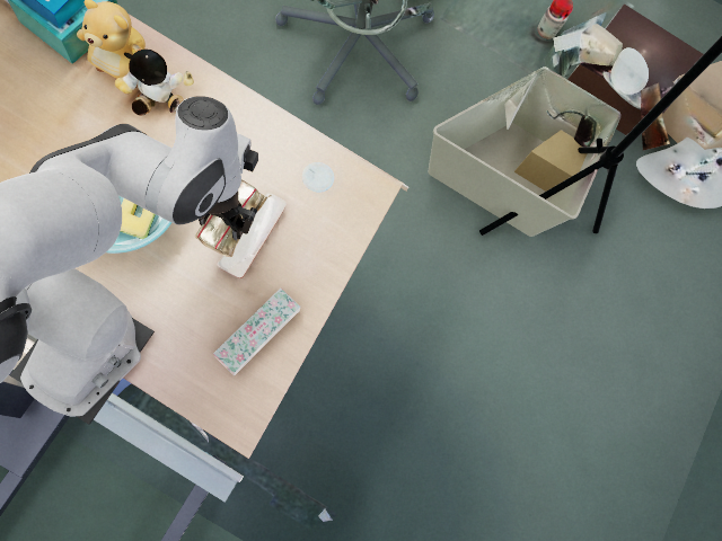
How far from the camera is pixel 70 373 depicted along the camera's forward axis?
1199mm

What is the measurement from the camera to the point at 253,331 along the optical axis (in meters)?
1.319

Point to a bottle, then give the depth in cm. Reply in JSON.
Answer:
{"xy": [555, 16], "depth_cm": 237.7}

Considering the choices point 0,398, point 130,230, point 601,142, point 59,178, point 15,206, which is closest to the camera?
point 15,206

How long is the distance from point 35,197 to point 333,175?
838 mm

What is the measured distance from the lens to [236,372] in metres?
1.314

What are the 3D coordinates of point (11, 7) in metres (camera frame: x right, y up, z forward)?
(-0.712, 0.537, 1.413)

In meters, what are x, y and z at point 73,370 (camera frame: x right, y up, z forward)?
(-0.496, -0.172, 1.197)

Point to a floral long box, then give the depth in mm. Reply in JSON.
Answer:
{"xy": [279, 313], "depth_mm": 1334}

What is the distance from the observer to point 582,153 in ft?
7.212

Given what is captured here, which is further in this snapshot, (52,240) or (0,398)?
(0,398)

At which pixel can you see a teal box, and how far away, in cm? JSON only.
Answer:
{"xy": [71, 49], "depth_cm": 141.7}

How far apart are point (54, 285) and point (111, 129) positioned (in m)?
0.230

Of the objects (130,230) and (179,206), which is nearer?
(179,206)

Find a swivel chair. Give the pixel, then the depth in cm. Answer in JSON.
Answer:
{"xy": [366, 10], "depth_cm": 215.8}

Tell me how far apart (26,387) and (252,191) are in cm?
54.4

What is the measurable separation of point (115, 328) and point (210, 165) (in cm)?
26.4

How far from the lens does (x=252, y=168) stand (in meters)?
1.155

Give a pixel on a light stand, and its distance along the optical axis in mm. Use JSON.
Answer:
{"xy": [608, 161], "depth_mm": 2011}

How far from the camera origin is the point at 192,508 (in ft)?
5.986

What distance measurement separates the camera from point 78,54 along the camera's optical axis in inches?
57.06

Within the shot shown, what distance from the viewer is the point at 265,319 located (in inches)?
52.29
